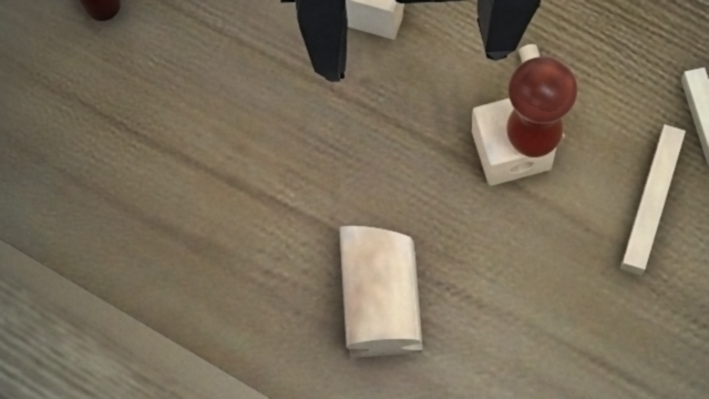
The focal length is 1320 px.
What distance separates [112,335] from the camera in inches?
17.73

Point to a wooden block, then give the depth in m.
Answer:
[380, 297], 0.555 m

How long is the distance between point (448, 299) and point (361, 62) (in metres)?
0.123

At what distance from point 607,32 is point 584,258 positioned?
0.113m

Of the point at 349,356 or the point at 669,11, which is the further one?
the point at 669,11

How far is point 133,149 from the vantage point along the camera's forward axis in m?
0.617

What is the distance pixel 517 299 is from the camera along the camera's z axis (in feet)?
1.915

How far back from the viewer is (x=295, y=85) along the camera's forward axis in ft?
2.045

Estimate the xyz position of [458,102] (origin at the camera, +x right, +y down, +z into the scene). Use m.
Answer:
(0.049, -0.045, 0.616)

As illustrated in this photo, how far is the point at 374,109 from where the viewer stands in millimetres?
617

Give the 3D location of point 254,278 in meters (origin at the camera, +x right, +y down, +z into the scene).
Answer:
(-0.045, 0.036, 0.593)

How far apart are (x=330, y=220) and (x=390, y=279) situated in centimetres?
5.5

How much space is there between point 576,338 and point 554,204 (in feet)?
0.205

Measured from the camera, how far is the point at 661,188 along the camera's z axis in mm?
587

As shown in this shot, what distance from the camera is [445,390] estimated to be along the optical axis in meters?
0.572

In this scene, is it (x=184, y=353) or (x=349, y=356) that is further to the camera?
(x=349, y=356)

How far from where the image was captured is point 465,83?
0.619 metres

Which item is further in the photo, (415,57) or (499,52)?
(415,57)
